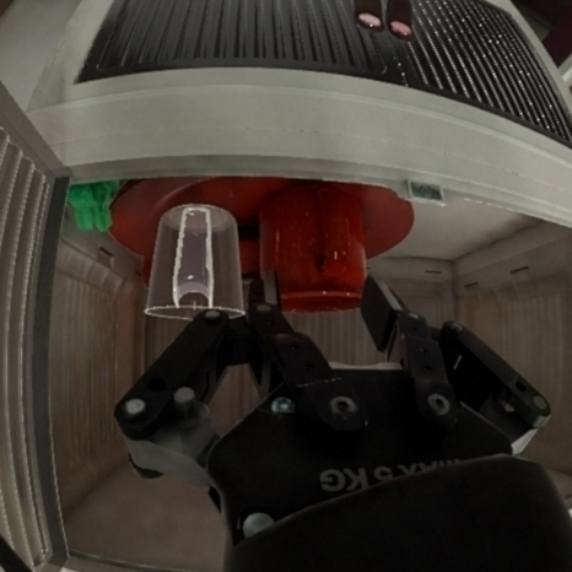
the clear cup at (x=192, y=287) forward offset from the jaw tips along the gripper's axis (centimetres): 5.0
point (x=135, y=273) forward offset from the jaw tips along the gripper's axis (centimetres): 19.1
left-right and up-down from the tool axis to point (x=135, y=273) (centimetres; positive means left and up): 17.1, -7.5
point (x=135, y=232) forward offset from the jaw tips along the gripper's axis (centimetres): 11.8
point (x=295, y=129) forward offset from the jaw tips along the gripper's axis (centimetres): 1.2
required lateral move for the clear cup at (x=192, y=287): left
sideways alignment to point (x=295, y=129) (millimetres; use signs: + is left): 14
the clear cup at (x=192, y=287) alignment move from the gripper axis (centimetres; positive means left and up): 7.5, -2.5
